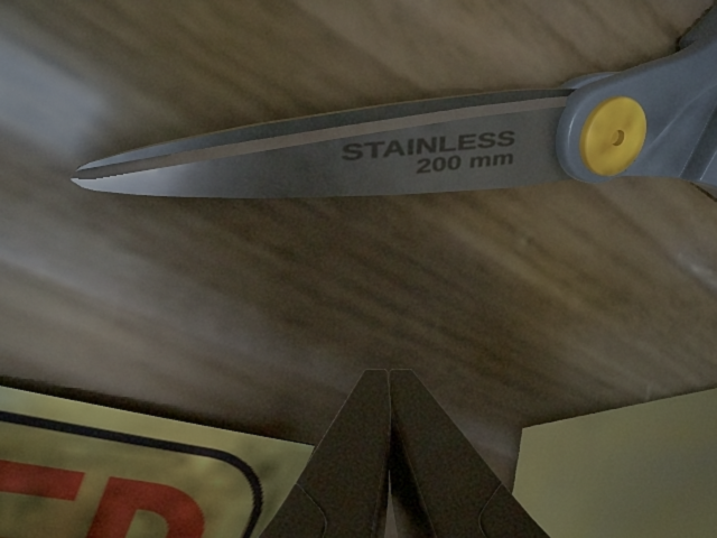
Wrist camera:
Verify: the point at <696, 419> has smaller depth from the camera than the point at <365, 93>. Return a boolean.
false

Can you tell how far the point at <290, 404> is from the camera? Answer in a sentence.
In camera coordinates, the point at <290, 404> has a depth of 13.0 cm.

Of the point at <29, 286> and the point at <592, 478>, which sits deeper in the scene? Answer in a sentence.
Seen from the camera, of the point at <29, 286> and the point at <592, 478> the further one is the point at <592, 478>.

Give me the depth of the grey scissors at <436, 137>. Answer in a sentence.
From the viewpoint of this photo, the grey scissors at <436, 137> are 11.2 cm away.

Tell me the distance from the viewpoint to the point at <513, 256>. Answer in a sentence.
Measured from the camera, the point at <513, 256> is 14.0 cm away.

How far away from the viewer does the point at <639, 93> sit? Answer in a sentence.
Relative to the camera, the point at <639, 93> sits at a depth of 12.3 cm.

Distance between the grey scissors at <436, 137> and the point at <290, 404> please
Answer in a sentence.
The grey scissors at <436, 137> and the point at <290, 404> sit about 5.9 cm from each other.

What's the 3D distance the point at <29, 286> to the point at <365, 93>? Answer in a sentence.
The Euclidean distance from the point at <29, 286> to the point at <365, 93> measures 6.3 cm.

